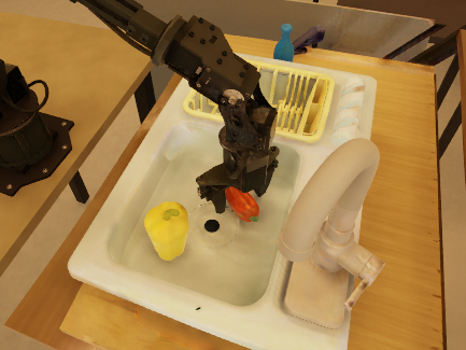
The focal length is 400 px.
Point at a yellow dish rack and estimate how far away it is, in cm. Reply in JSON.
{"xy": [312, 113], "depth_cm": 53.3}
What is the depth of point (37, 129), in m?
0.59
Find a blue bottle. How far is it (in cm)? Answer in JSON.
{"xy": [282, 47], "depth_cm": 63.8}
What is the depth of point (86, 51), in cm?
83.2
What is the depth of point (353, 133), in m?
0.47
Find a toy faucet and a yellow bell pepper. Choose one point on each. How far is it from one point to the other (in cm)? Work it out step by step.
Toy faucet: pixel (308, 287), depth ≈ 35.3 cm
Yellow bell pepper: pixel (164, 233), depth ≈ 40.7 cm
Offset in the image plane ≈ 13.6 cm
Depth offset = 40.7 - 35.3 = 5.4 cm
Total distance = √(offset in the image plane² + depth offset²) = √(13.6² + 5.4²) = 14.6 cm
